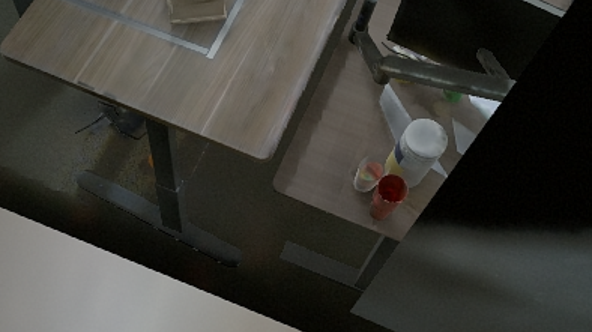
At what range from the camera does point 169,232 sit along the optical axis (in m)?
2.45

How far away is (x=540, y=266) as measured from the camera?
1541 millimetres

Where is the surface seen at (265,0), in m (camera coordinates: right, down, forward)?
(-0.084, -0.452, 1.891)

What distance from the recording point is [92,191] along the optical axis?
2490mm

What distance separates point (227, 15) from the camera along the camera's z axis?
73.06 inches

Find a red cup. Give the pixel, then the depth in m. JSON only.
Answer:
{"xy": [385, 191], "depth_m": 1.742}

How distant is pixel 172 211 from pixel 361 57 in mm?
813

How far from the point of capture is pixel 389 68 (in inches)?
68.33

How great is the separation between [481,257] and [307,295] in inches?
37.79

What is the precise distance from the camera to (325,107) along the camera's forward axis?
1900 mm

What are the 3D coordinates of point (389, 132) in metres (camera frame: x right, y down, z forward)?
(0.256, -0.090, 1.885)

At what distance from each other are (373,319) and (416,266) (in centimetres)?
62.5

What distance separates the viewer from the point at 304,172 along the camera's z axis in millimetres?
1807

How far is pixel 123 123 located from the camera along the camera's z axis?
2.66 meters

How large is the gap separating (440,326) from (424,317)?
0.06 m

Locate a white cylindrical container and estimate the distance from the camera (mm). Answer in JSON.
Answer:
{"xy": [407, 166], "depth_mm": 1697}

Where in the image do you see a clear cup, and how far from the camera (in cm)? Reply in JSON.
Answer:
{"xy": [359, 182], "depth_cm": 174.8}

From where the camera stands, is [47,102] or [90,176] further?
[47,102]

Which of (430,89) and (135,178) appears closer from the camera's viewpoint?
(430,89)

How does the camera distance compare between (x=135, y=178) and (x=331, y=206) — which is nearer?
(x=331, y=206)
